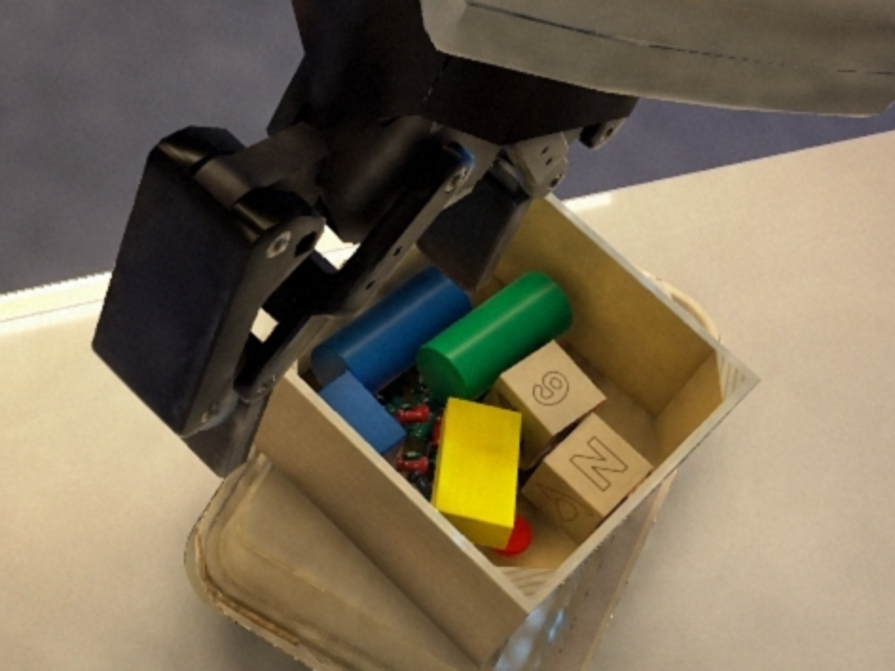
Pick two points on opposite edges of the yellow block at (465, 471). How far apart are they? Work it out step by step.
Real size ≈ 2.9 cm
Edges: (436, 468), (517, 478)
Apparent size = √((517 - 436)² + (478 - 468)²) = 82 px
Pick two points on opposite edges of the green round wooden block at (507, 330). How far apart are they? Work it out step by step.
Real size ≈ 6.2 cm
Edges: (427, 388), (562, 292)
Apparent size = √((562 - 427)² + (388 - 292)²) = 166 px
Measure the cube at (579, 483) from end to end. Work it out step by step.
Real size ≈ 4.0 cm
Edges: (548, 516), (622, 440)
Apparent size = √((622 - 548)² + (516 - 440)²) = 106 px
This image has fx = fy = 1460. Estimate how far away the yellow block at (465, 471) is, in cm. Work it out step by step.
Depth = focal length · real size / apparent size = 1460 · 2.9 / 82 = 51.6 cm
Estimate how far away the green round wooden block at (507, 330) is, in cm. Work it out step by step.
Depth = focal length · real size / apparent size = 1460 · 6.2 / 166 = 54.5 cm
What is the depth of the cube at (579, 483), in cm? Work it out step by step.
Depth = focal length · real size / apparent size = 1460 · 4.0 / 106 = 55.1 cm
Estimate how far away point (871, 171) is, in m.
0.750
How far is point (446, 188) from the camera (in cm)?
28.7
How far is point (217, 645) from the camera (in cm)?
58.1
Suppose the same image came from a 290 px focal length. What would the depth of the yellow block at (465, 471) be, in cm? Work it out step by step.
Depth = focal length · real size / apparent size = 290 · 2.9 / 82 = 10.3 cm
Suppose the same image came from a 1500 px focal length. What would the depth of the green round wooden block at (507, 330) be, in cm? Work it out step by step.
Depth = focal length · real size / apparent size = 1500 · 6.2 / 166 = 56.0 cm
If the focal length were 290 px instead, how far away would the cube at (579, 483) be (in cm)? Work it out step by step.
Depth = focal length · real size / apparent size = 290 · 4.0 / 106 = 10.9 cm
